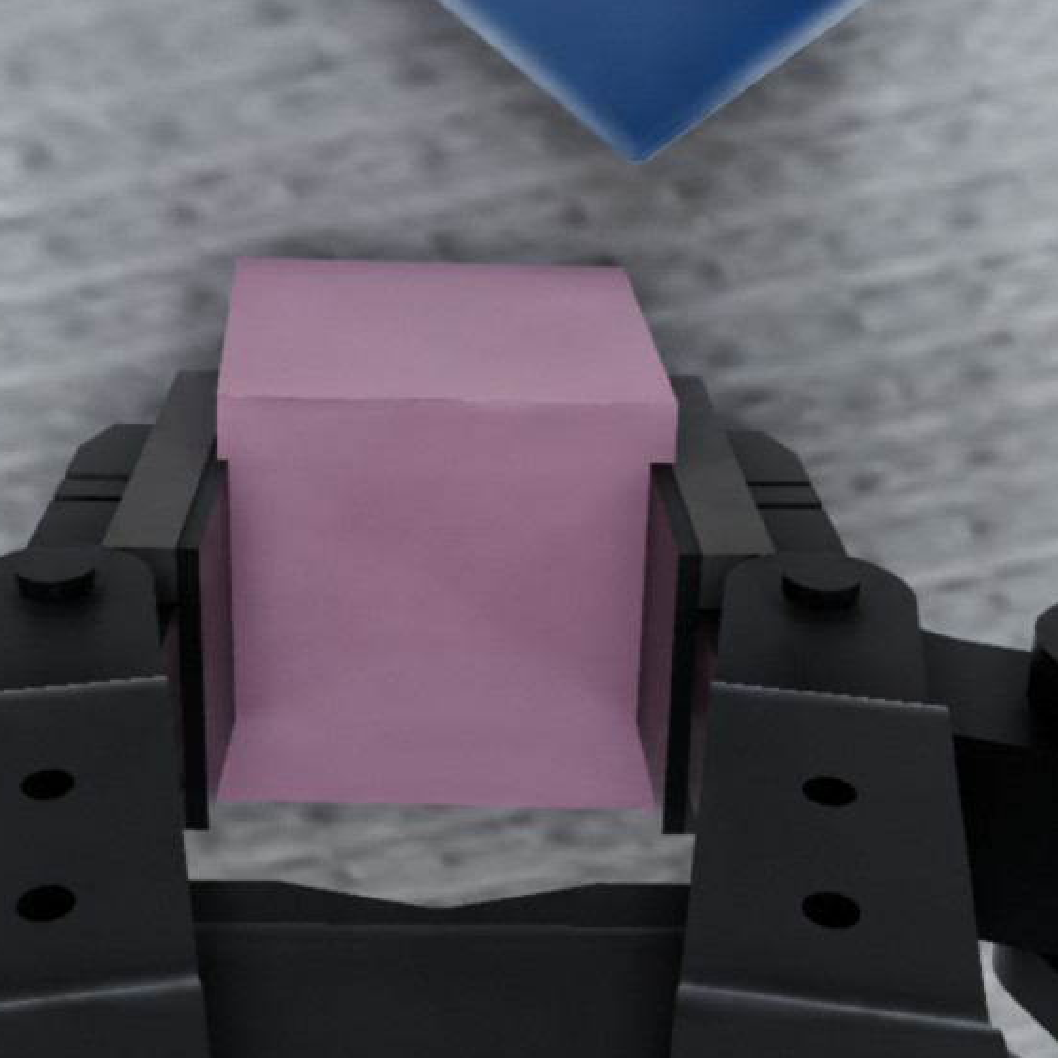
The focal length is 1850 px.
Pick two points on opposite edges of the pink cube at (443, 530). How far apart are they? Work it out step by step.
Physical span ≈ 4.6 cm
Edges: (436, 805), (451, 262)
Span in the image = √((451 − 436)² + (805 − 262)²) = 543 px
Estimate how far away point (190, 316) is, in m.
0.166
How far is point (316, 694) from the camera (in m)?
0.144
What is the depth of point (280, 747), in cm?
14.5
